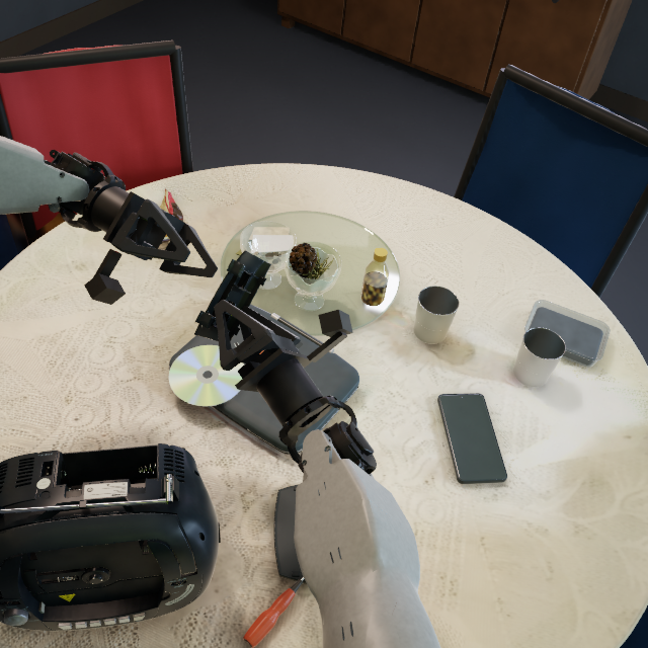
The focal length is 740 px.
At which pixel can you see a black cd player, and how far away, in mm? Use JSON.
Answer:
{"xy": [125, 535], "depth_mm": 795}

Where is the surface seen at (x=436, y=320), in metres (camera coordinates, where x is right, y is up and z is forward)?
(0.189, 0.006, 1.232)

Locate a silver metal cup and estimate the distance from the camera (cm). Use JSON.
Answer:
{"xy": [532, 370], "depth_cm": 120.2}

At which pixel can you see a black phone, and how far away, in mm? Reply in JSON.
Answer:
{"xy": [472, 410], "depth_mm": 1182}

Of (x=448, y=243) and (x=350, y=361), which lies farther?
(x=448, y=243)

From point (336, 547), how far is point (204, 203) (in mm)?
972

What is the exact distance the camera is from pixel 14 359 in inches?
46.63

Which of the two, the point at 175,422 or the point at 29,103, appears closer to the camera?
the point at 175,422

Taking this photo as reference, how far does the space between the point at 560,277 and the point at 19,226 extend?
1114 millimetres

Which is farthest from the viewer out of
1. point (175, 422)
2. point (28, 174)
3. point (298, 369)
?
point (175, 422)

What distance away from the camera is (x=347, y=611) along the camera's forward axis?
0.627 m

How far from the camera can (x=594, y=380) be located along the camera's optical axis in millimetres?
1263

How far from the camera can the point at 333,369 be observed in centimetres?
118.1

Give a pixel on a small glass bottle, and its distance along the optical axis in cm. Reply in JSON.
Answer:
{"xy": [376, 284], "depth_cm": 128.3}

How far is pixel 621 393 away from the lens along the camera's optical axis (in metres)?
1.247

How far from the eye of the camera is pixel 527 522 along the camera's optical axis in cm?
106.5

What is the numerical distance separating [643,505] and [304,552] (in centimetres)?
64.3

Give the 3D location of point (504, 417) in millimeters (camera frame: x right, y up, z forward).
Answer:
(293, -152, 1192)

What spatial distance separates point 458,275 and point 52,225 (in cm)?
89.2

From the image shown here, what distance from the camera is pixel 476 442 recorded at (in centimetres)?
114.0

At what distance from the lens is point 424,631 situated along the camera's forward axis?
0.616 metres
